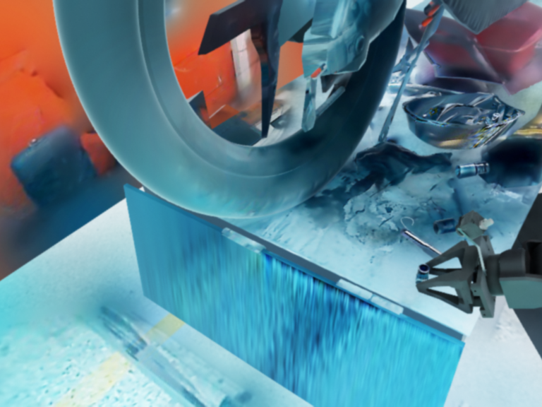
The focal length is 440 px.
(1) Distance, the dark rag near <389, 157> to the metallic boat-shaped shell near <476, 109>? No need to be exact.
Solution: 25 centimeters.
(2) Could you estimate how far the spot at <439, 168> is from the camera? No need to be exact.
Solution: 85 centimeters.
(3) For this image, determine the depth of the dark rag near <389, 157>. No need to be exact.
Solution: 87 centimeters.
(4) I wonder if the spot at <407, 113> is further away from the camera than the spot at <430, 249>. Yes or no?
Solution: Yes.
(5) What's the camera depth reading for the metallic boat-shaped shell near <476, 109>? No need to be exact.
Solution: 93 centimeters.
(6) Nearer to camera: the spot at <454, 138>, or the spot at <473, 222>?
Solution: The spot at <473, 222>.
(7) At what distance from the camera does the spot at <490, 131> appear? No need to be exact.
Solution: 86 centimeters.
